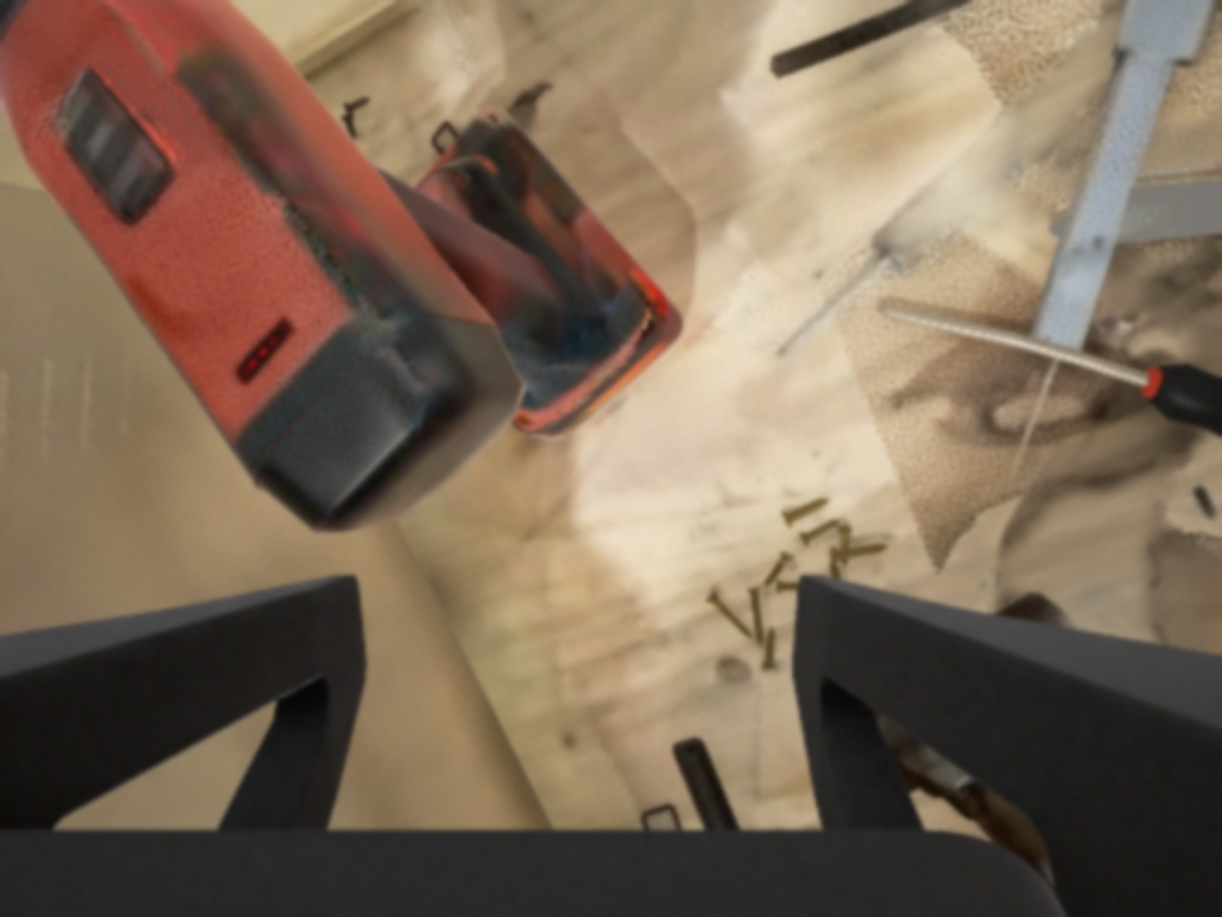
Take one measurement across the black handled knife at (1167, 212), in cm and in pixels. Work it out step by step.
Real span ~ 1.9 cm
Opposite edges: (1165, 184), (1170, 238)
Span in pixels = sqrt((1170 - 1165)**2 + (238 - 184)**2) = 54 px
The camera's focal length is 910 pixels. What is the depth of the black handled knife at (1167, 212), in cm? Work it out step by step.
Depth = focal length * real span / span in pixels = 910 * 1.9 / 54 = 32.0 cm
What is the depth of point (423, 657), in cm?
38.4
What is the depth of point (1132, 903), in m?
0.04
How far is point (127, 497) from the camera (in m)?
0.29
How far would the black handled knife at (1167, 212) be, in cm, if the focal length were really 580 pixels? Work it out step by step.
Depth = focal length * real span / span in pixels = 580 * 1.9 / 54 = 20.4 cm
